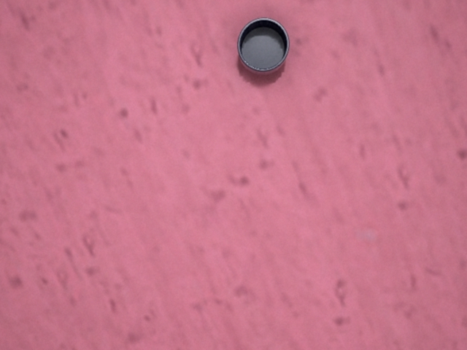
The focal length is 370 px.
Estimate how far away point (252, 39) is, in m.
0.136
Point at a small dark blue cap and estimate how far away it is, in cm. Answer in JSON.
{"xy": [265, 35], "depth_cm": 13.5}
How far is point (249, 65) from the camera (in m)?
0.129
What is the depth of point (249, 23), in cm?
12.8
